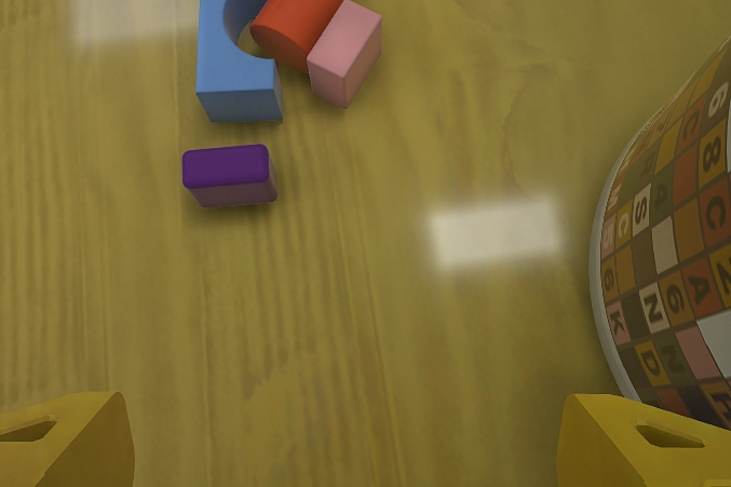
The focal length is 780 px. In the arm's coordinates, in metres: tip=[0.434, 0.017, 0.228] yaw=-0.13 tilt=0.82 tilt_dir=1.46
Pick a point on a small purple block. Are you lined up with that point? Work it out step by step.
Small purple block: at (212, 187)
Going straight down, the gripper lands at: (362, 431)
Gap right in the image ≈ -0.049 m
Gap up in the image ≈ 0.078 m
Image right, in the arm's axes = (cos(yaw), sin(yaw)) = (cos(-0.13), sin(-0.13)) = (0.992, -0.130)
Image up, in the arm's axes = (-sin(yaw), cos(yaw)) = (0.130, 0.992)
Move = gap right × image right + gap up × image up = -0.049 × (0.992, -0.130) + 0.078 × (0.130, 0.992) = (-0.038, 0.084) m
New position = tip + move = (0.434, 0.017) + (-0.038, 0.084) = (0.396, 0.101) m
Length of the move = √((-0.038)² + 0.084²) = 0.092 m
Lined up (within 0.02 m)? 0.092 ≥ 0.02, so no
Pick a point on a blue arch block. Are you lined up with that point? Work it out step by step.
Blue arch block: at (218, 67)
Going straight down, the gripper lands at: (362, 431)
Gap right in the image ≈ -0.047 m
Gap up in the image ≈ 0.122 m
Image right, in the arm's axes = (cos(yaw), sin(yaw)) = (cos(-0.13), sin(-0.13)) = (0.992, -0.130)
Image up, in the arm's axes = (-sin(yaw), cos(yaw)) = (0.130, 0.992)
Move = gap right × image right + gap up × image up = -0.047 × (0.992, -0.130) + 0.122 × (0.130, 0.992) = (-0.031, 0.127) m
New position = tip + move = (0.434, 0.017) + (-0.031, 0.127) = (0.403, 0.144) m
Length of the move = √((-0.031)² + 0.127²) = 0.131 m
Lined up (within 0.02 m)? 0.131 ≥ 0.02, so no
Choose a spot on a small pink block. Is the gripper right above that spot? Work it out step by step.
Small pink block: at (337, 51)
Going straight down, the gripper lands at: (362, 431)
Gap right in the image ≈ -0.005 m
Gap up in the image ≈ 0.126 m
Image right, in the arm's axes = (cos(yaw), sin(yaw)) = (cos(-0.13), sin(-0.13)) = (0.992, -0.130)
Image up, in the arm's axes = (-sin(yaw), cos(yaw)) = (0.130, 0.992)
Move = gap right × image right + gap up × image up = -0.005 × (0.992, -0.130) + 0.126 × (0.130, 0.992) = (0.011, 0.126) m
New position = tip + move = (0.434, 0.017) + (0.011, 0.126) = (0.445, 0.143) m
Length of the move = √(0.011² + 0.126²) = 0.126 m
Lined up (within 0.02 m)? 0.126 ≥ 0.02, so no
